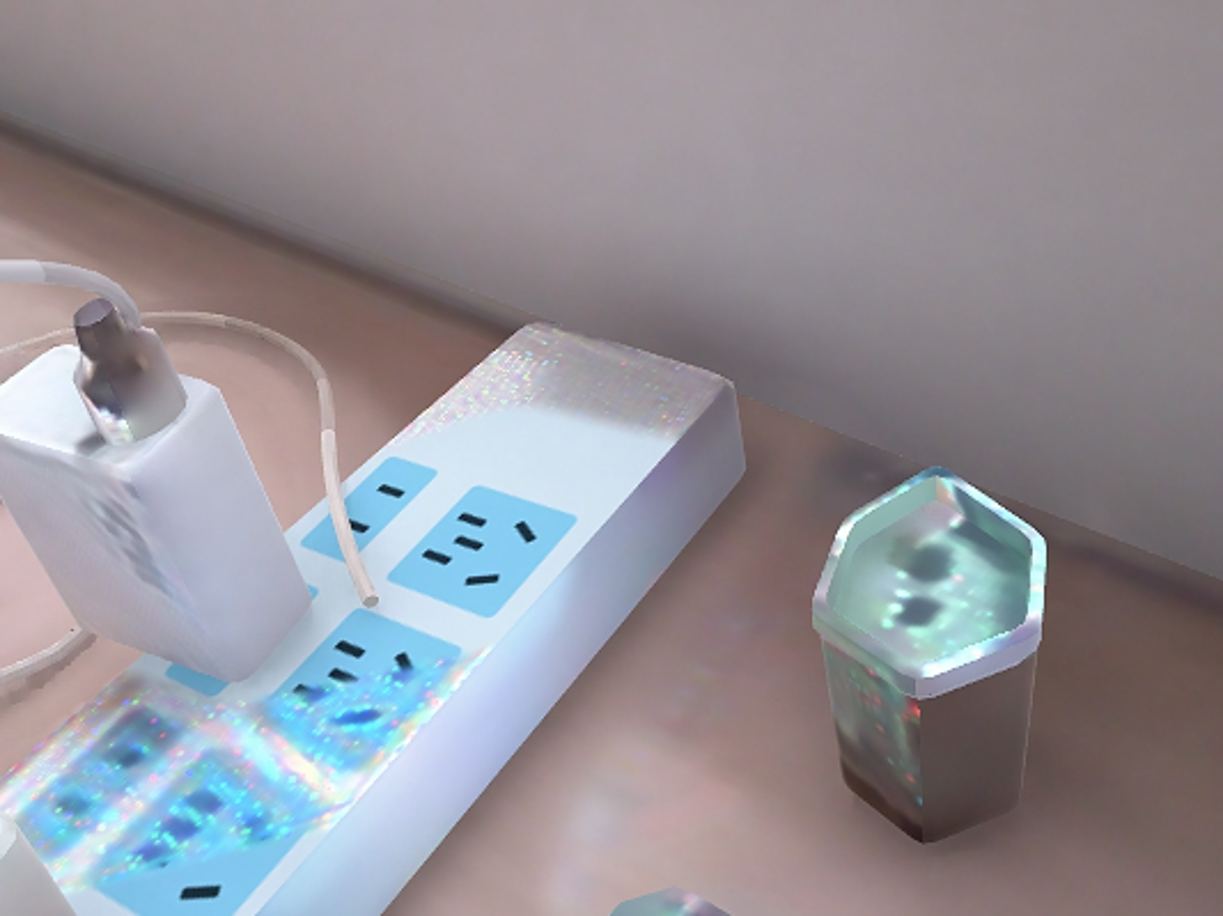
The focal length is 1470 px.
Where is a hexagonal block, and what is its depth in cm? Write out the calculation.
Pixel: (891, 754)
Endpoints: (835, 739), (1025, 749)
Size in the image = √((1025 − 835)² + (749 − 739)²) = 190 px
Real size ≈ 3.4 cm
Depth = focal length × real size ÷ size in the image = 1470 × 3.4 ÷ 190 = 26.3 cm
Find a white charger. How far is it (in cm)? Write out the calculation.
Pixel: (92, 510)
Endpoints: (52, 348), (249, 677)
Size in the image = √((249 − 52)² + (677 − 348)²) = 383 px
Real size ≈ 7.6 cm
Depth = focal length × real size ÷ size in the image = 1470 × 7.6 ÷ 383 = 29.2 cm
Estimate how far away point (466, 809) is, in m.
0.294
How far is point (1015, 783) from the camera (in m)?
0.266
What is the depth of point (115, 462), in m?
0.261
